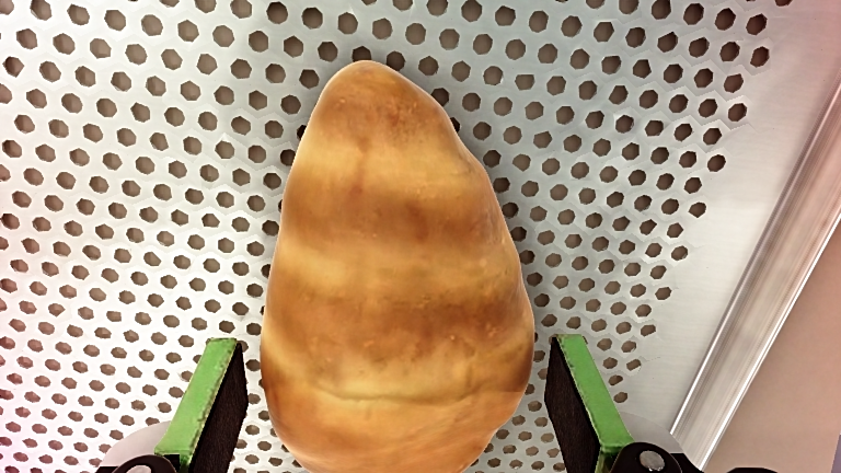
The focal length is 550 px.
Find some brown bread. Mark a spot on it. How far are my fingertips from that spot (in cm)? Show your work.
Where the fingertips would meet: pixel (397, 342), depth ≈ 15.8 cm
Brown bread: pixel (368, 238), depth ≈ 11.2 cm
Forward = object depth − fingertip depth = 11.2 − 15.8 = -4.6 cm
Right of the fingertips ≈ -0.4 cm
Down from the fingertips ≈ -3.0 cm
Total distance = √(forward² + right² + down²) = √((-4.6)² + (-0.4)² + (-3.0)²) = 5.5 cm
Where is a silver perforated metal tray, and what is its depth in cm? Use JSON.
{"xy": [756, 187], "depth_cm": 15.2}
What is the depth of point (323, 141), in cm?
11.2
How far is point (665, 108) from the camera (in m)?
0.141
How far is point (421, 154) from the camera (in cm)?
11.1
